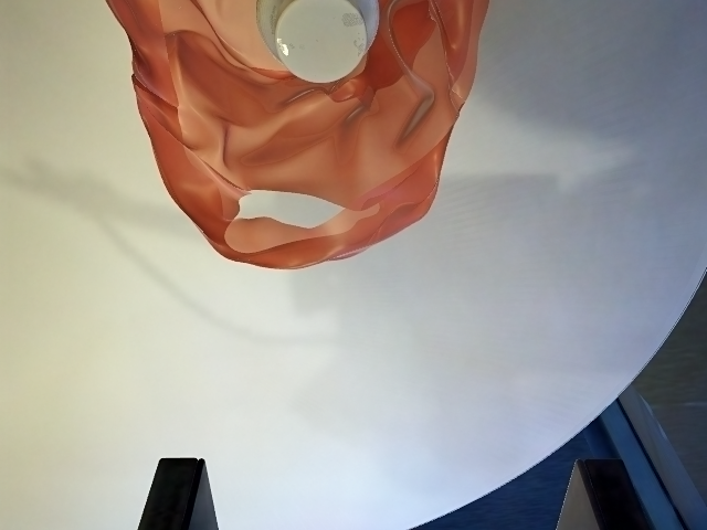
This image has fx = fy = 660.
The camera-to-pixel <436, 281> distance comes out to 51.4 cm.
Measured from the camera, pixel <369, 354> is 56.3 cm away.
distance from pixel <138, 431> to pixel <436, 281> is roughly 30.7 cm
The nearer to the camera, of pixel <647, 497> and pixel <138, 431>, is pixel <138, 431>.
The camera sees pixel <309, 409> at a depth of 60.4 cm.
